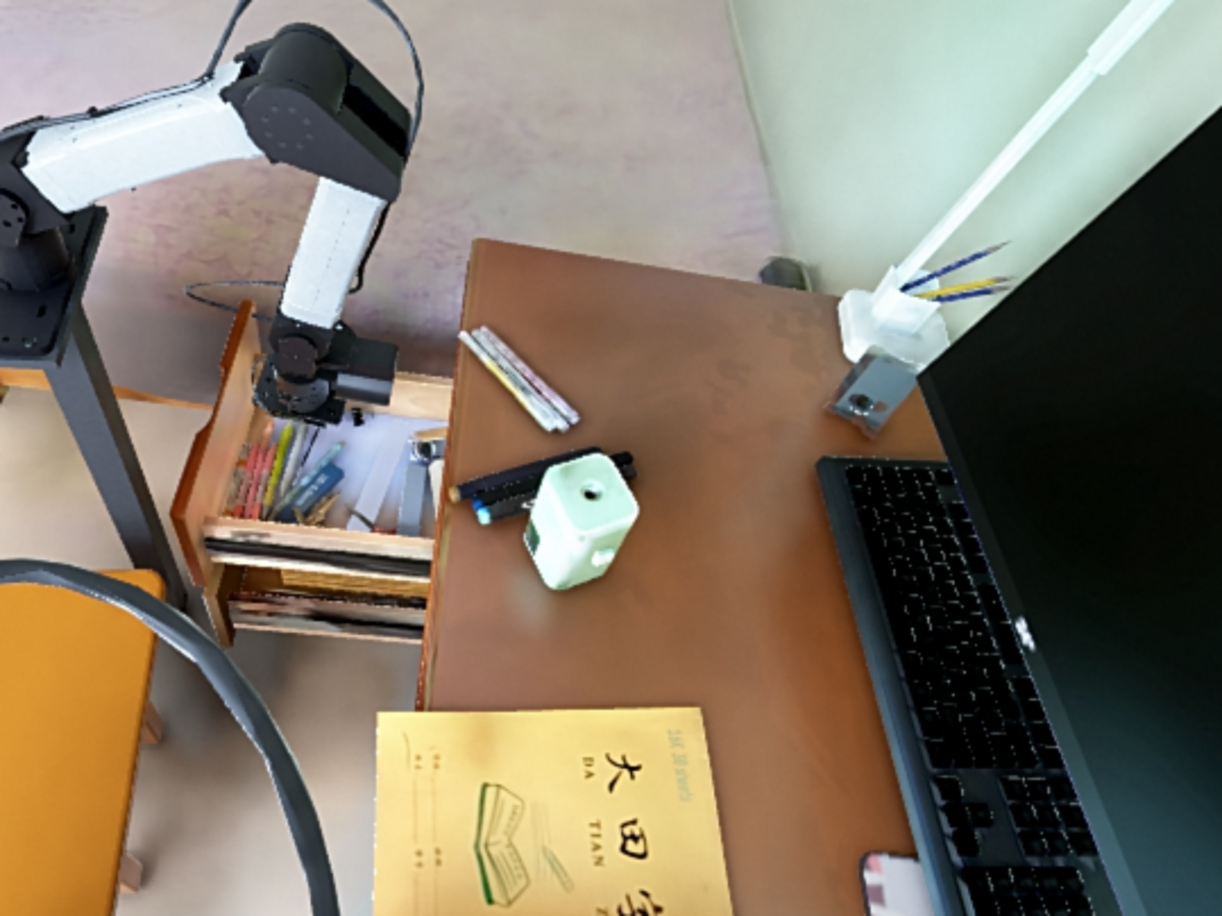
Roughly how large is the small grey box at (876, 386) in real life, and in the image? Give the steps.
Physical size ~ 8.1 cm
Edges: (850, 421), (897, 358)
Apparent size = sqrt((897 - 850)**2 + (421 - 358)**2) = 79 px
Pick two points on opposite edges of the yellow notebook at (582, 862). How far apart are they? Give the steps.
Physical size ~ 24.6 cm
Edges: (374, 866), (722, 860)
Apparent size = sqrt((722 - 374)**2 + (866 - 860)**2) = 348 px
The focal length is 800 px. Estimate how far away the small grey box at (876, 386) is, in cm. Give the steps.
Distance from the camera = focal length * physical size / apparent size = 800 * 8.1 / 79 = 82.0 cm
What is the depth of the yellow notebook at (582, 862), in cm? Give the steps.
Distance from the camera = focal length * physical size / apparent size = 800 * 24.6 / 348 = 56.6 cm
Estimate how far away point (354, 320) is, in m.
1.252
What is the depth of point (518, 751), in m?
0.594
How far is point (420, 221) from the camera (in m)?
1.343
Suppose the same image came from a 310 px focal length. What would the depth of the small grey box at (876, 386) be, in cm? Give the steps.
Distance from the camera = focal length * physical size / apparent size = 310 * 8.1 / 79 = 31.8 cm
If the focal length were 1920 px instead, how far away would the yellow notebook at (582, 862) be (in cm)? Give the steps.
Distance from the camera = focal length * physical size / apparent size = 1920 * 24.6 / 348 = 135.7 cm
